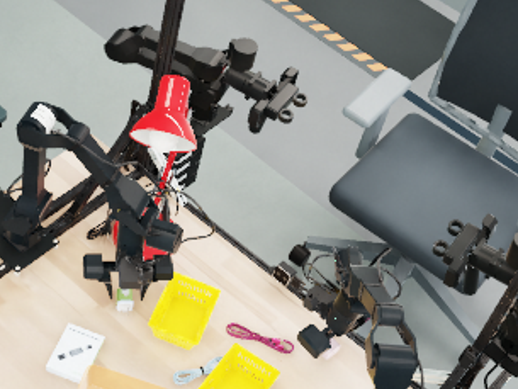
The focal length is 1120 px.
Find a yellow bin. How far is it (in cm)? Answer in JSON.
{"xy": [174, 310], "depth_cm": 239.4}
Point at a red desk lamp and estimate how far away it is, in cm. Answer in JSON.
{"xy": [168, 107], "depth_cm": 215.4}
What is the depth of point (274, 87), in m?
2.638
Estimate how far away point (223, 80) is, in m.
2.664
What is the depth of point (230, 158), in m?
3.845
